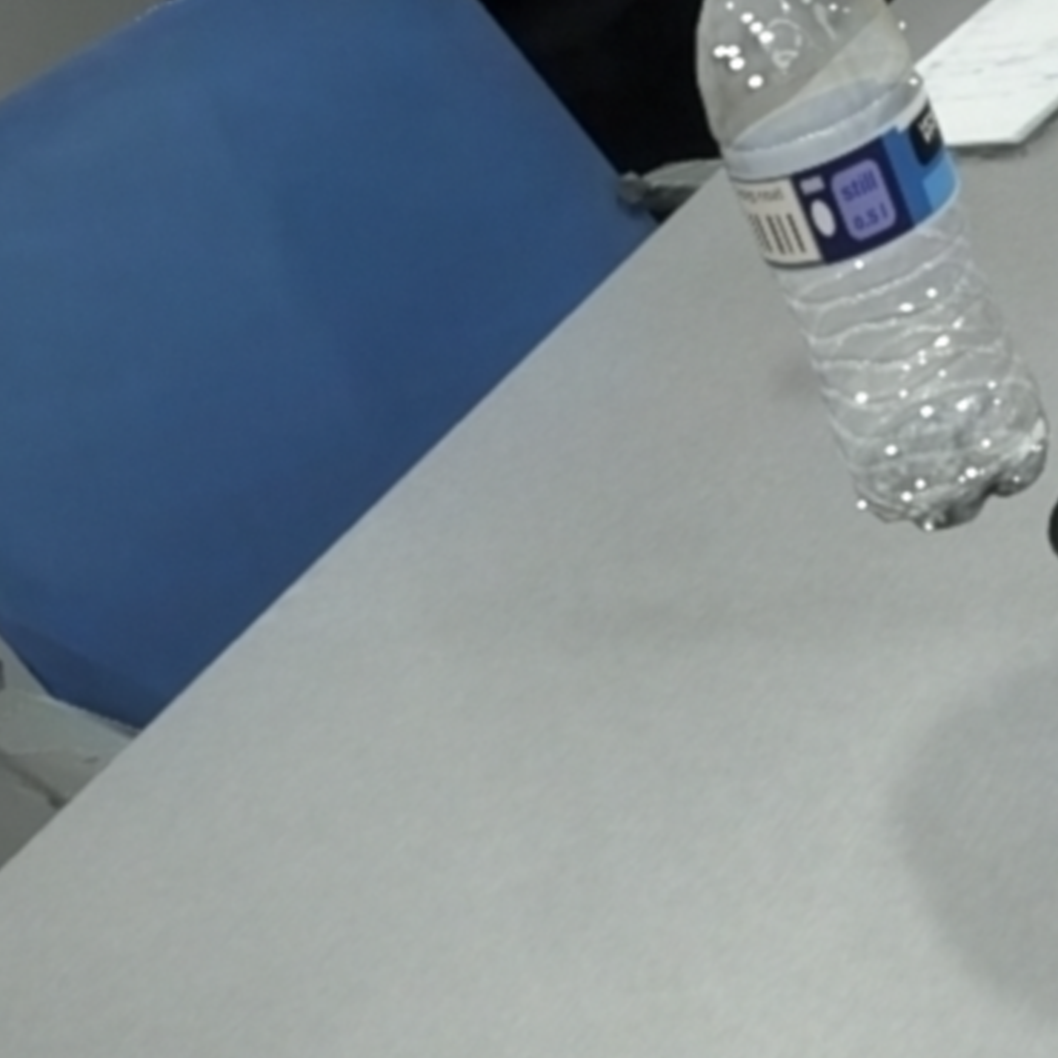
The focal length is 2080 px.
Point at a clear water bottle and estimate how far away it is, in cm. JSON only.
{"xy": [885, 235], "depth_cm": 59.8}
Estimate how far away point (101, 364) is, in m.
1.105
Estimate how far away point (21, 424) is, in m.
1.079
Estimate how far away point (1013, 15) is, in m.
1.030
